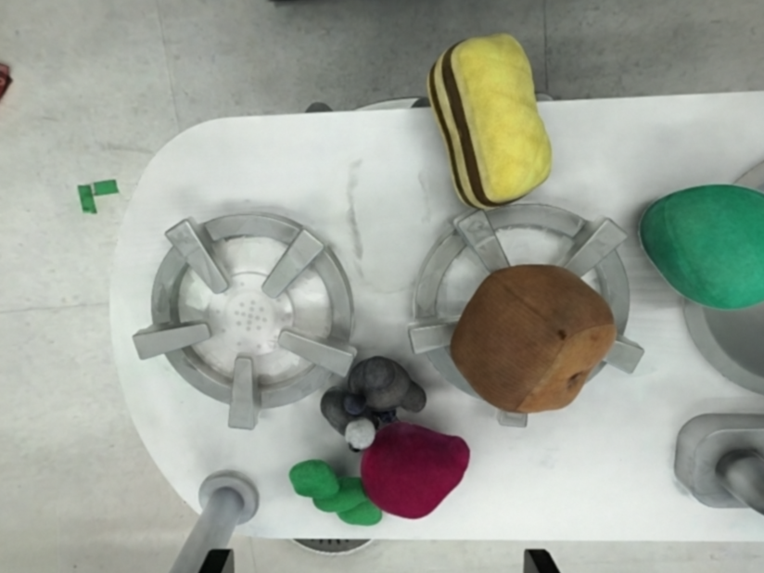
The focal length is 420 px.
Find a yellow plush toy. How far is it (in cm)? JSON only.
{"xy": [501, 134], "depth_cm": 20.0}
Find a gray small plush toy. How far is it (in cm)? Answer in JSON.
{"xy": [386, 388], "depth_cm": 25.1}
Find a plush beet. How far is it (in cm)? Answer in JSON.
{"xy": [391, 464], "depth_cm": 24.6}
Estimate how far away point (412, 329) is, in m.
0.25
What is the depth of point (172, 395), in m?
0.29
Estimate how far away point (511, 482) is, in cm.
29.2
